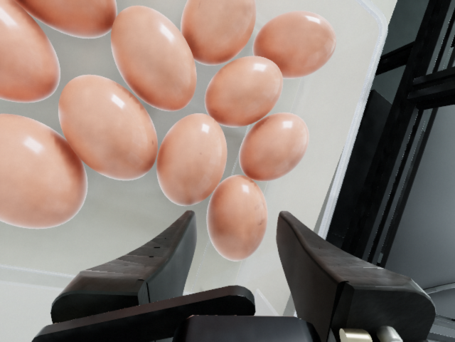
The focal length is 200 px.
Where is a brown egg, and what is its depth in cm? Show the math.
Location: (229, 213)
Opposite edges: (237, 174), (237, 261)
Span in the image = 261 - 174 = 87 px
True span: about 5.5 cm
Depth = focal length * true span / span in the image = 200 * 5.5 / 87 = 12.6 cm
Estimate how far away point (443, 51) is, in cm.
27.5
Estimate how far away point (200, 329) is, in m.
0.03
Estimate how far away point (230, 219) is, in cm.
11.8
